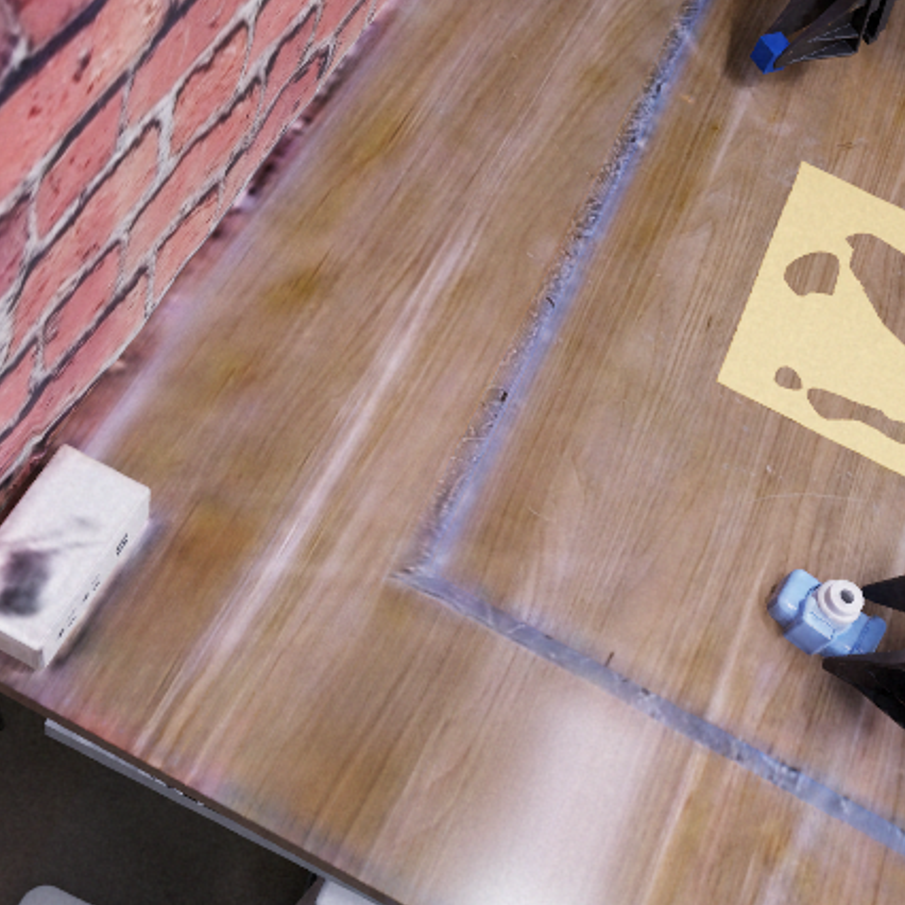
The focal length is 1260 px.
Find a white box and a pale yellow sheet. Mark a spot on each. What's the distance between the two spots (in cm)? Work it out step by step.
White box: pixel (35, 542), depth ≈ 85.2 cm
Pale yellow sheet: pixel (827, 360), depth ≈ 113.4 cm
Offset across the image ≈ 65.1 cm
Depth offset = 113.4 − 85.2 = 28.2 cm
Straight-line distance = √(offset across the image² + depth offset²) = √(65.1² + 28.2²) = 70.9 cm
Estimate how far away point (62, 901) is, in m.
1.582
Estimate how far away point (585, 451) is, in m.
1.035
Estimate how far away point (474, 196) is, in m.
1.136
